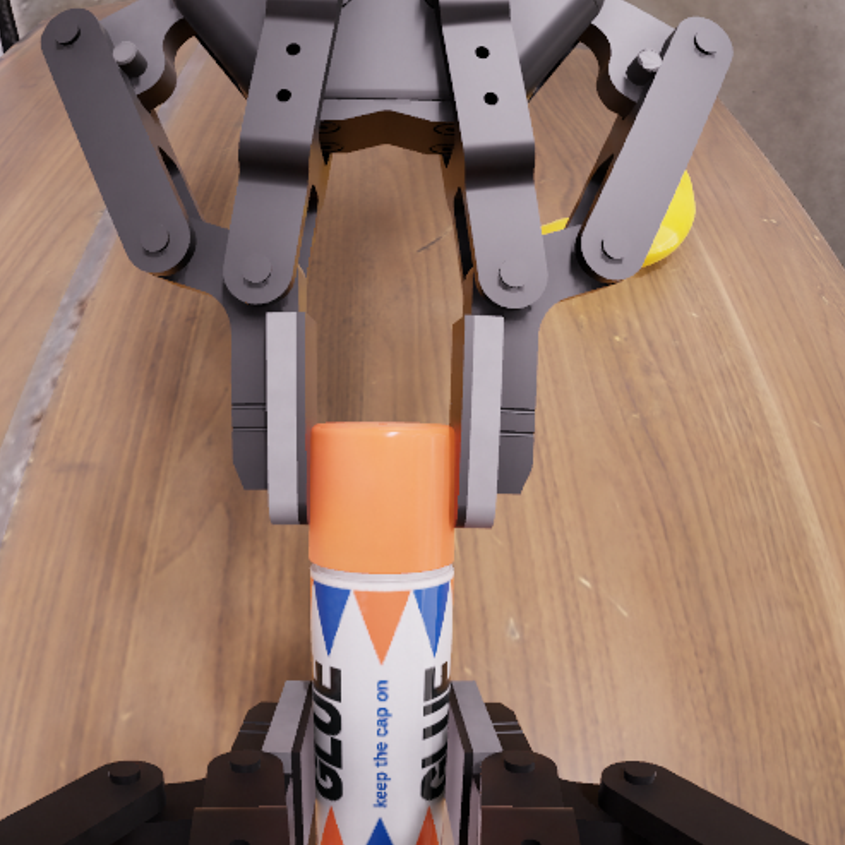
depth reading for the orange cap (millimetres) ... 124
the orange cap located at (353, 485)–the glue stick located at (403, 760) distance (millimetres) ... 51
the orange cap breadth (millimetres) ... 25
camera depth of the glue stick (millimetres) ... 132
